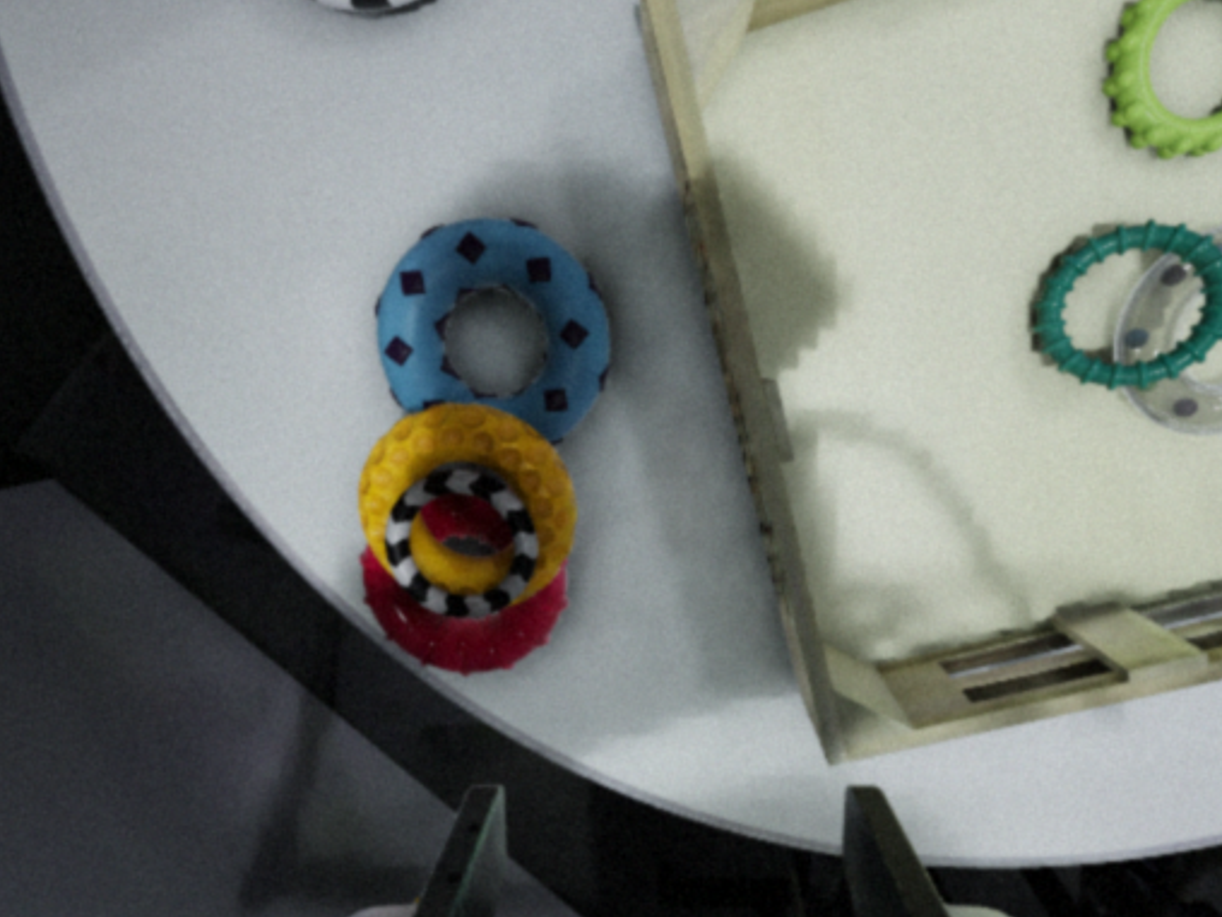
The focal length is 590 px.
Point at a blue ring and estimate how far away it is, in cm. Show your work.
Position in the image: (482, 244)
Edges: (377, 296), (608, 349)
Apparent size = sqrt((608 - 377)^2 + (349 - 296)^2) = 237 px
True size: about 9.4 cm
Distance = focal length * true size / apparent size = 590 * 9.4 / 237 = 23.4 cm
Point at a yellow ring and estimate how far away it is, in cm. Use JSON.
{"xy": [441, 432], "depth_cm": 22.3}
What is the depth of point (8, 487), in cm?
132.1
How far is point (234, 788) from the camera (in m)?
1.238
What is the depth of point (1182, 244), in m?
0.220
